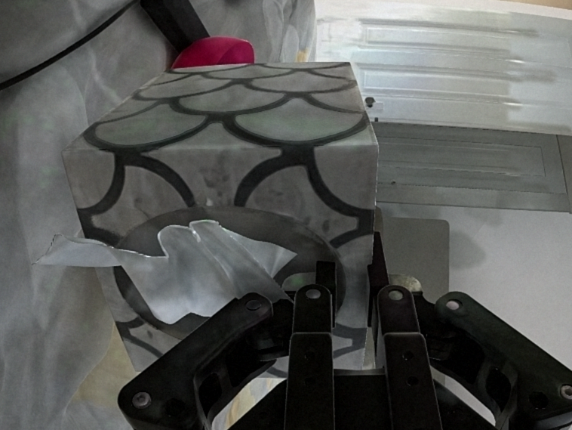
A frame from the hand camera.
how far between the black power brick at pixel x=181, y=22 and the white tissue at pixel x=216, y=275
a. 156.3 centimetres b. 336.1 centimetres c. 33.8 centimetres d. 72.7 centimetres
c
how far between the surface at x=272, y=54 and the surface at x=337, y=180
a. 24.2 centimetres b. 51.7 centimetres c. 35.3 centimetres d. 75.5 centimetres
b
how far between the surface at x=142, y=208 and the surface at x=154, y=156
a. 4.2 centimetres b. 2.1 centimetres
b
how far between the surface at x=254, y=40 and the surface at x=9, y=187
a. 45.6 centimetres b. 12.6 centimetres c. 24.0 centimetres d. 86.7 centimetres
a
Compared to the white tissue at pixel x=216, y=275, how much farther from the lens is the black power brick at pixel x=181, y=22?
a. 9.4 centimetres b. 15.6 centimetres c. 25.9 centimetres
c
